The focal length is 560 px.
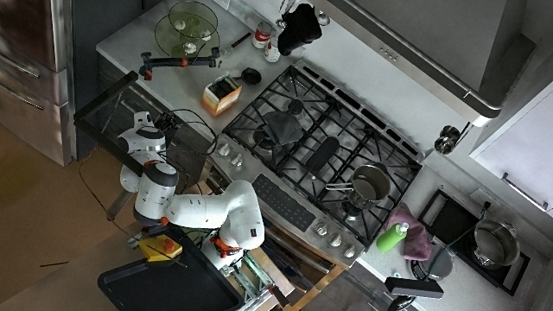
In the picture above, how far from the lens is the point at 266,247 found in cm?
261.4

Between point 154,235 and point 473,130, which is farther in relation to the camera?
point 473,130

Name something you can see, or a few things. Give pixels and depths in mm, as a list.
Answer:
- green bottle (396,230): 2186 mm
- steel pot (483,248): 2434 mm
- pink cloth (422,244): 2294 mm
- black oven mitt (293,35): 2127 mm
- small green glass cake stand (198,20): 2391 mm

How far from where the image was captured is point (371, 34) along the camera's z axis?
1751 millimetres

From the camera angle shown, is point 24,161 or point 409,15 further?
point 24,161

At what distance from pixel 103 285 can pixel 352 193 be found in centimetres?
102.1

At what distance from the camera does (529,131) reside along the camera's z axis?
5.977ft

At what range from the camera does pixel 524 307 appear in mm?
2375

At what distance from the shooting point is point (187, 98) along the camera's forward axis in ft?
7.937

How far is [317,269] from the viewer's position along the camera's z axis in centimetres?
247.3

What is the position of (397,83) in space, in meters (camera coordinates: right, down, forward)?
(0.528, -0.316, 2.445)

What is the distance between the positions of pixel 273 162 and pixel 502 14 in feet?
3.461

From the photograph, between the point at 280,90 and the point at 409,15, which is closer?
the point at 409,15

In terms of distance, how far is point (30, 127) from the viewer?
9.372 feet

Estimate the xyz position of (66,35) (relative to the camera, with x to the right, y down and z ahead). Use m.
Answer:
(-0.857, -0.489, 2.280)

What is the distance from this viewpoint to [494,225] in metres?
2.448

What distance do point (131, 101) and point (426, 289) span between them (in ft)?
5.310

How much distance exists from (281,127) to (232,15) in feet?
2.322
